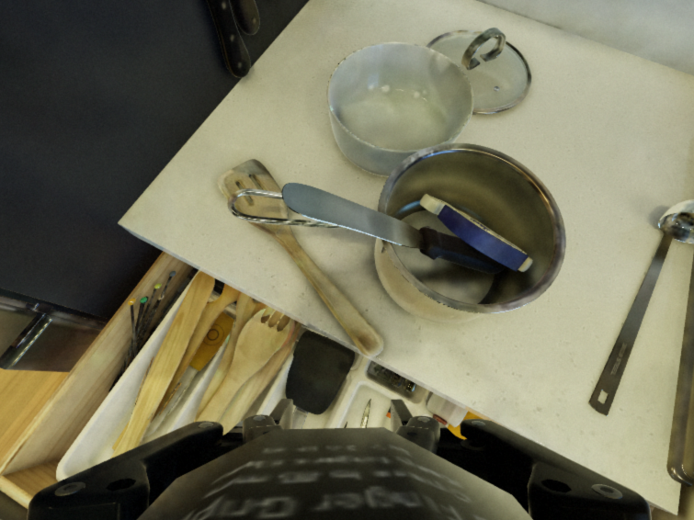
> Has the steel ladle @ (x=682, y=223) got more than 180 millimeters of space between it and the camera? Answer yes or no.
Yes.
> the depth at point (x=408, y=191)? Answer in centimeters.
Approx. 37.4 centimeters.
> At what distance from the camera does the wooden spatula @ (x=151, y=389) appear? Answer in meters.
Approx. 0.447 meters.
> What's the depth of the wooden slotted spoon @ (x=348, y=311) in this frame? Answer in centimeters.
Approx. 35.9 centimeters.
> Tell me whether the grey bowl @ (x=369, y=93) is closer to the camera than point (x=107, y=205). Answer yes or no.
No.
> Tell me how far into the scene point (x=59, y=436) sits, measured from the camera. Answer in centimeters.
Approx. 42.0 centimeters.
